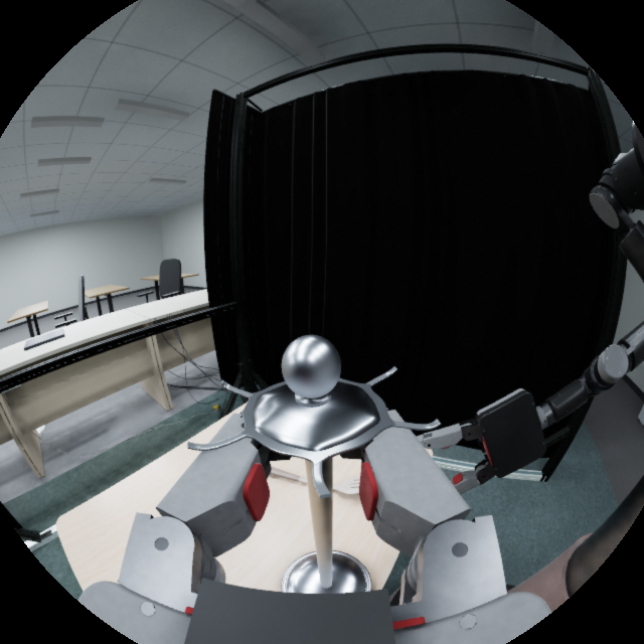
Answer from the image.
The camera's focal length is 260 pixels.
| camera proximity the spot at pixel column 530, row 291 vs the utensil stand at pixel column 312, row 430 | the utensil stand at pixel column 312, row 430 |
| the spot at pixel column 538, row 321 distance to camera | 1001 mm |
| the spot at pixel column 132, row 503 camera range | 357 mm |
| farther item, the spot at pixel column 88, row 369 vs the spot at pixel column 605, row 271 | the spot at pixel column 88, row 369 |
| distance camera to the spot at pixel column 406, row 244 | 1283 mm |
